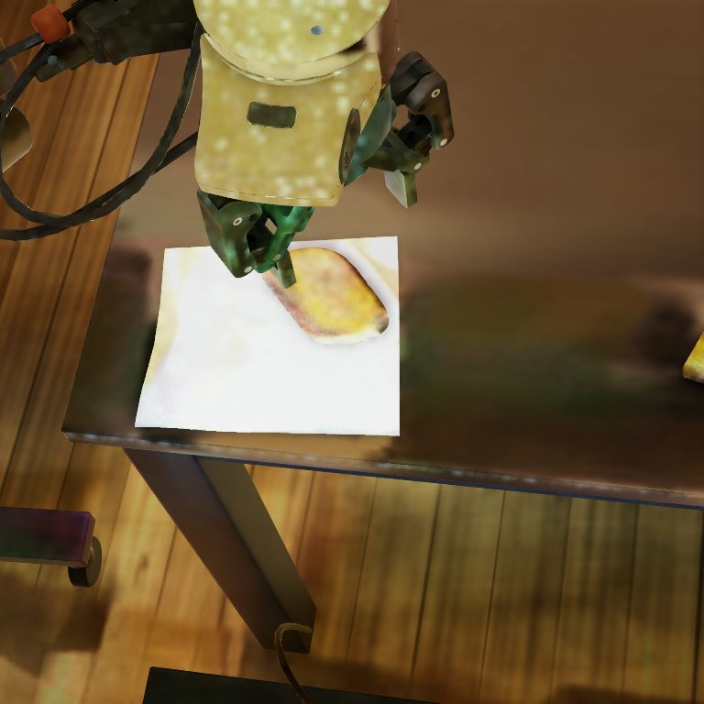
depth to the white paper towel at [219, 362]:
998 millimeters
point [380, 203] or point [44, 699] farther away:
point [44, 699]
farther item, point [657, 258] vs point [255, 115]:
point [657, 258]
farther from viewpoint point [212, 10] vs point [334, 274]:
point [334, 274]
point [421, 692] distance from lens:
1613 millimeters
